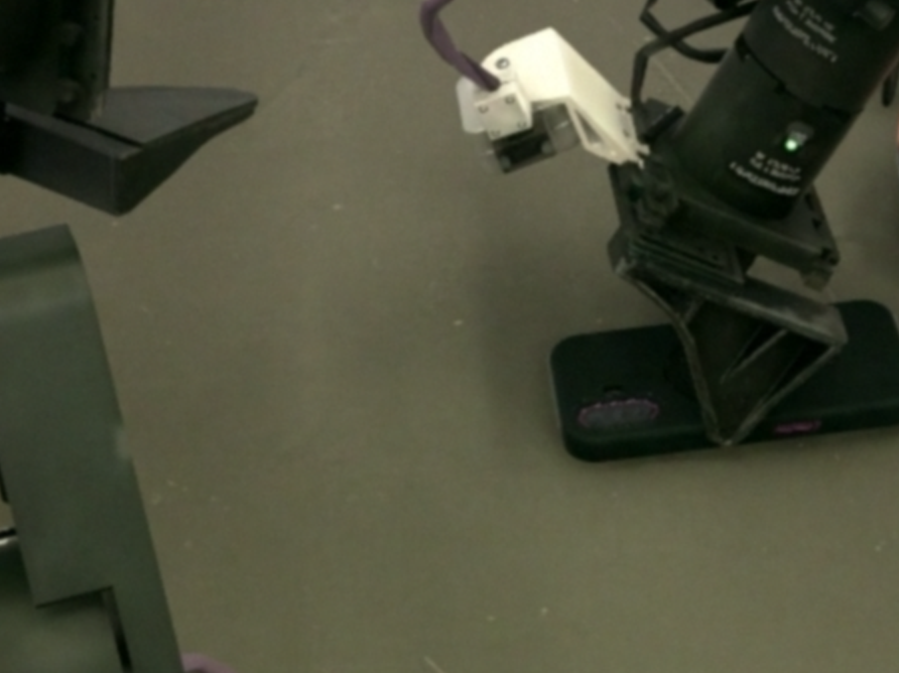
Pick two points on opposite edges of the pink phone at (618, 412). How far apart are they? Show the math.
Real span ≈ 3.3 cm
Edge pixels: (577, 418), (656, 408)
Apparent span = √((656 − 577)² + (418 − 408)²) = 80 px
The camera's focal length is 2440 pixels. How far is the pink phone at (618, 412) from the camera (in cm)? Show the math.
Depth = focal length × real span ÷ apparent span = 2440 × 3.3 ÷ 80 = 100.7 cm
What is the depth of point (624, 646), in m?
0.946
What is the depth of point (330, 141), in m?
1.209
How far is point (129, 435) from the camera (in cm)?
105.1
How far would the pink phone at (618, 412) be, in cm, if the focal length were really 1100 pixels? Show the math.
Depth = focal length × real span ÷ apparent span = 1100 × 3.3 ÷ 80 = 45.4 cm
